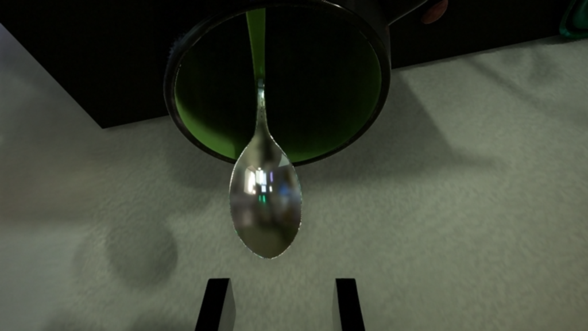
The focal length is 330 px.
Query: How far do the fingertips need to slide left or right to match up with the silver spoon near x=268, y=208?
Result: left: 0.8 centimetres
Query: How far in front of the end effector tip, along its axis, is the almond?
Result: approx. 16.5 centimetres
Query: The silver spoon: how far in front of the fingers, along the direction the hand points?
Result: approx. 4.3 centimetres
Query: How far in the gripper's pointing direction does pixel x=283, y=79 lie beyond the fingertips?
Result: approx. 13.0 centimetres
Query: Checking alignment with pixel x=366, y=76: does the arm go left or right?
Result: right
